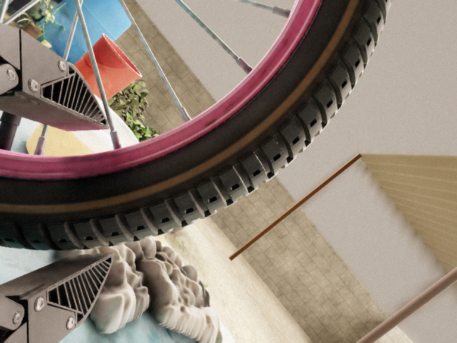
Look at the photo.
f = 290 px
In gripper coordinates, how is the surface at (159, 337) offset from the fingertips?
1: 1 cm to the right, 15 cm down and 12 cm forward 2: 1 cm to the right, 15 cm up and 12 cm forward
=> 1
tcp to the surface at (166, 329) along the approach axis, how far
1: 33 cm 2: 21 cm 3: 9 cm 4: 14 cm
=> 4
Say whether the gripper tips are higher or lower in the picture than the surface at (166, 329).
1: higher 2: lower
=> 1
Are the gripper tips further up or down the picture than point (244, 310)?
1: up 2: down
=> 1
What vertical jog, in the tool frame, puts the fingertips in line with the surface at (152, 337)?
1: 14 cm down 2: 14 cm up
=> 1
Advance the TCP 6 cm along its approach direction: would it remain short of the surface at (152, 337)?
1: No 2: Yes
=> 2
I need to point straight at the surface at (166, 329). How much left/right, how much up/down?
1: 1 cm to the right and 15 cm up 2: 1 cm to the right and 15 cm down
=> 2
